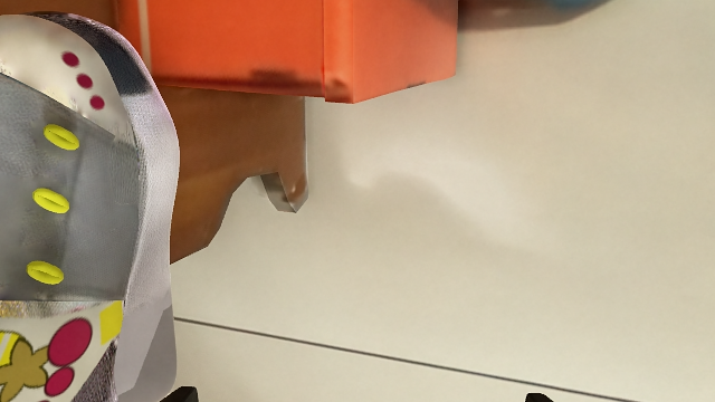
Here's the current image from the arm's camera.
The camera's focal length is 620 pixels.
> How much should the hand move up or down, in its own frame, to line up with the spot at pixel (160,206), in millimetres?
Down 12 mm.
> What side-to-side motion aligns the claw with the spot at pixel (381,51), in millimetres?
Right 7 mm.
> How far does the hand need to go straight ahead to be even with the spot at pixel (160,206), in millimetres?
123 mm.
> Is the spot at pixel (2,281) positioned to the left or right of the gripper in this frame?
Left.
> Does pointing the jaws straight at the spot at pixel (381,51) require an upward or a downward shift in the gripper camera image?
Up.
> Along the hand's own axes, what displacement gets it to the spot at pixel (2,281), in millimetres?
Left 107 mm, down 12 mm and forward 67 mm.
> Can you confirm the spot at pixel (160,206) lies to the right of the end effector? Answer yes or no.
No.
